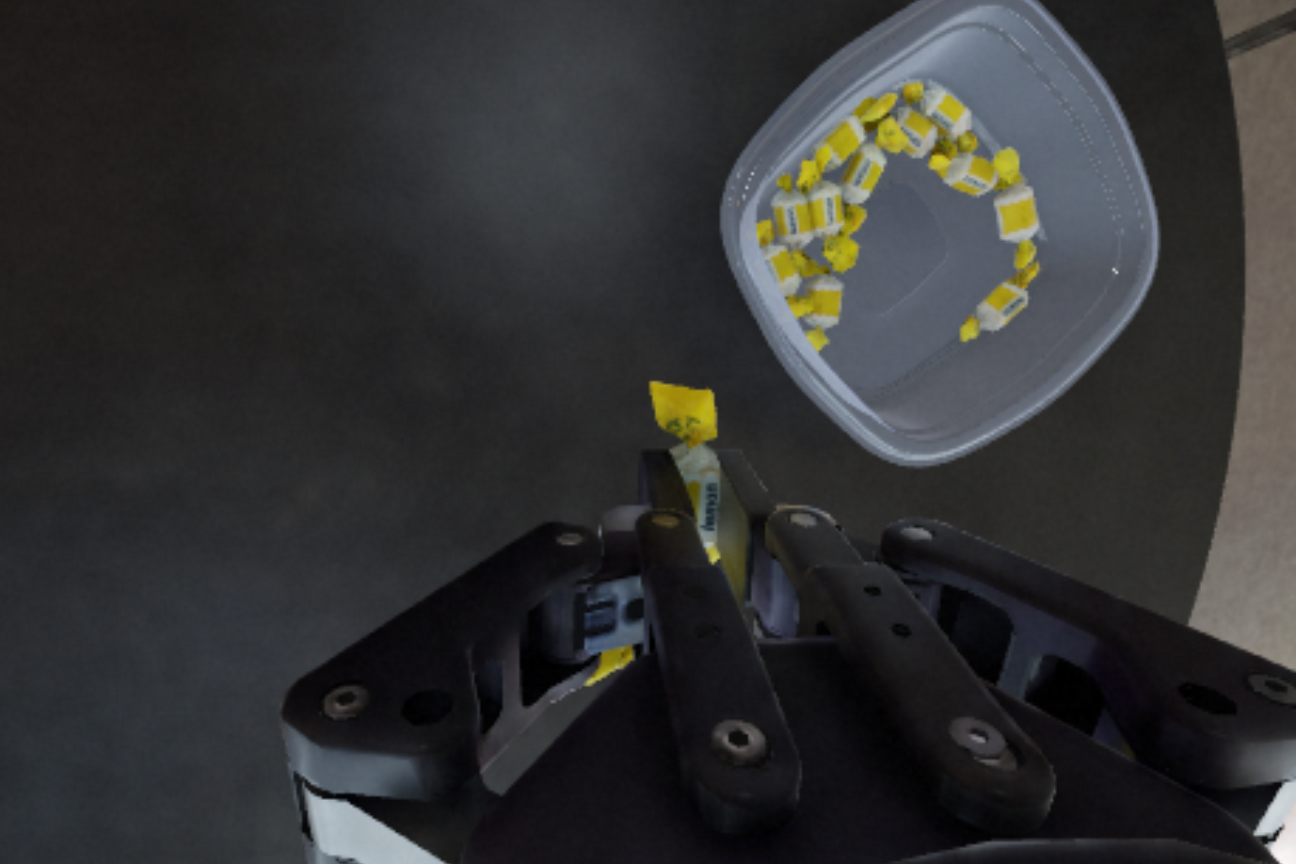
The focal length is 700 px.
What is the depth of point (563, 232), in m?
0.334
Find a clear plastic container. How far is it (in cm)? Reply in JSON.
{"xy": [955, 264], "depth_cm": 34.9}
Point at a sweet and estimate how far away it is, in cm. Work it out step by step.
Pixel: (837, 258)
Edge pixels: (809, 161), (846, 271)
Size in the image = sqrt((846 - 809)^2 + (271 - 161)^2) = 116 px
Actual size: about 5.3 cm
Distance from the camera = focal length * actual size / size in the image = 700 * 5.3 / 116 = 32.0 cm
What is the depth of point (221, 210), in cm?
32.2
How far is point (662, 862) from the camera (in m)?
0.066
